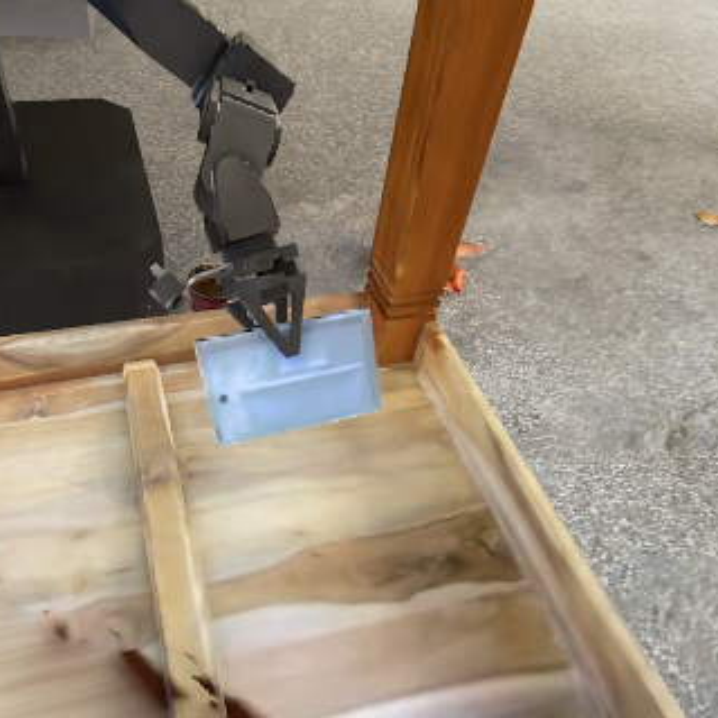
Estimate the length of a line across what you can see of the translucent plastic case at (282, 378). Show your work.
Physical size ~ 18.0 cm
Endpoints: (204, 394), (376, 359)
Size in the image = sqrt((376 - 204)**2 + (394 - 359)**2) = 176 px
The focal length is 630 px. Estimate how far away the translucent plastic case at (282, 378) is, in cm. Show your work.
Distance from the camera = focal length * physical size / size in the image = 630 * 18.0 / 176 = 64.4 cm
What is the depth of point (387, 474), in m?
0.718
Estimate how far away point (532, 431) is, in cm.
127.9
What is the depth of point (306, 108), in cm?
206.5
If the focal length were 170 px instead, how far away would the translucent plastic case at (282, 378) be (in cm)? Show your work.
Distance from the camera = focal length * physical size / size in the image = 170 * 18.0 / 176 = 17.4 cm
